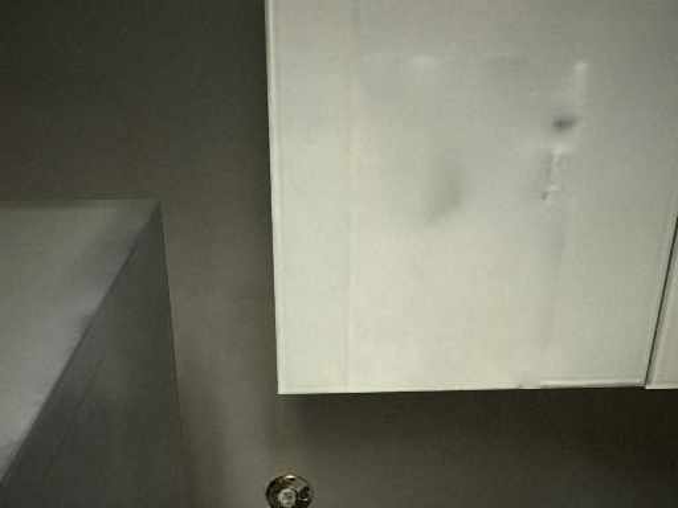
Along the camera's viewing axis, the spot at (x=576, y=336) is 68.8cm out.
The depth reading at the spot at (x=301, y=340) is 67.2cm.
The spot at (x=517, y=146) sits 61.1cm from the camera.
